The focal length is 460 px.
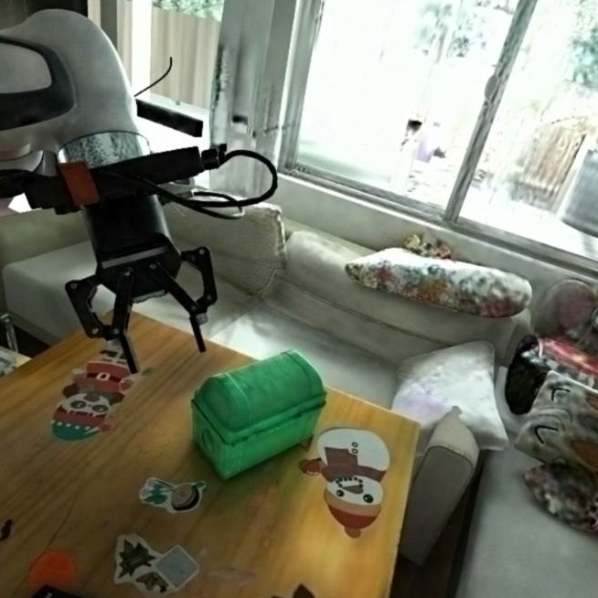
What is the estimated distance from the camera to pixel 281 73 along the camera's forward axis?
2.074 m

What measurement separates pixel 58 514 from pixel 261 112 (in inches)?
81.42

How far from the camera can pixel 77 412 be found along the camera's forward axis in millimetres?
537

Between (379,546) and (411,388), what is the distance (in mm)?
1114

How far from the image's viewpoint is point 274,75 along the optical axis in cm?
209.2

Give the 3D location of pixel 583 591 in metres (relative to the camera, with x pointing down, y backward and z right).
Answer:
(0.665, -1.009, 0.648)

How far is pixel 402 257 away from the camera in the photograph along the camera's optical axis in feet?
5.948

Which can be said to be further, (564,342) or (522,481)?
(564,342)

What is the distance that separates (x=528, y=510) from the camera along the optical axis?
46.58 inches

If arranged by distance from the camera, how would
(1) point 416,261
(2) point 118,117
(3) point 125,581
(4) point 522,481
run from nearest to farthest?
(3) point 125,581, (2) point 118,117, (4) point 522,481, (1) point 416,261

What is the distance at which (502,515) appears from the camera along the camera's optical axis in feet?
3.803

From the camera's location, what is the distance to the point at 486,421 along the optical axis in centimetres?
131.4

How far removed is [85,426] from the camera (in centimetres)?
52.2

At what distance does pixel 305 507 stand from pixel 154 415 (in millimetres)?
212

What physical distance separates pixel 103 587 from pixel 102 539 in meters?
0.044

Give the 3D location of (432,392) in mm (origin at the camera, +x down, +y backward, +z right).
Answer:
(301, -1448, 431)

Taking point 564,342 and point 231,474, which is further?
point 564,342
